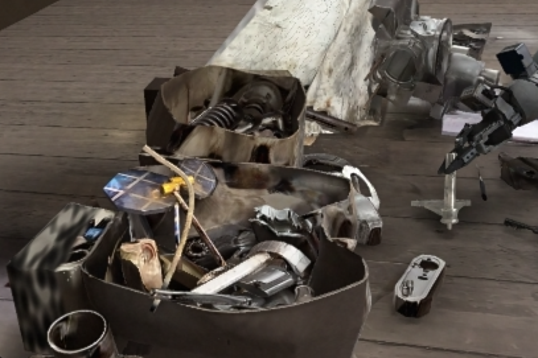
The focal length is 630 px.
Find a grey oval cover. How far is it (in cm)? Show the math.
Location: (409, 300)
Edge pixels: (402, 277), (437, 295)
Apparent span = √((437 − 402)² + (295 − 277)²) = 39 px
Real span ≈ 5.5 cm
Distance from the camera = focal length × real span ÷ apparent span = 630 × 5.5 ÷ 39 = 88.8 cm
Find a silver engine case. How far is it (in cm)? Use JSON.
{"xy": [403, 58], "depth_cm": 135.4}
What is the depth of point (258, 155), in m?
1.029
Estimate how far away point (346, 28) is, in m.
1.376
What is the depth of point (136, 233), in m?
0.961
